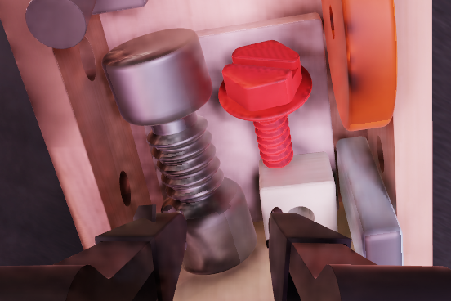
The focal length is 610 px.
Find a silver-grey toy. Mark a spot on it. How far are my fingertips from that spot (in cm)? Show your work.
Where the fingertips would meet: pixel (227, 231), depth ≈ 16.3 cm
Silver-grey toy: pixel (216, 217), depth ≈ 23.0 cm
Ahead = object depth - fingertip depth = 23.0 - 16.3 = 6.7 cm
Right of the fingertips ≈ -0.7 cm
Down from the fingertips ≈ 0.0 cm
Straight-line distance = sqrt(ahead^2 + right^2 + down^2) = sqrt(6.7^2 + (-0.7)^2 + 0.0^2) = 6.7 cm
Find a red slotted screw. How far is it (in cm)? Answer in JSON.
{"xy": [252, 95], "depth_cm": 20.6}
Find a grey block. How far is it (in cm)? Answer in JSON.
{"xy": [367, 186], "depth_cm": 22.2}
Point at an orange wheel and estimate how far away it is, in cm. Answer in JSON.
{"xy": [363, 23], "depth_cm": 16.4}
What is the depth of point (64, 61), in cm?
18.9
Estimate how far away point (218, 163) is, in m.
0.234
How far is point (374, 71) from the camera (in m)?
0.170
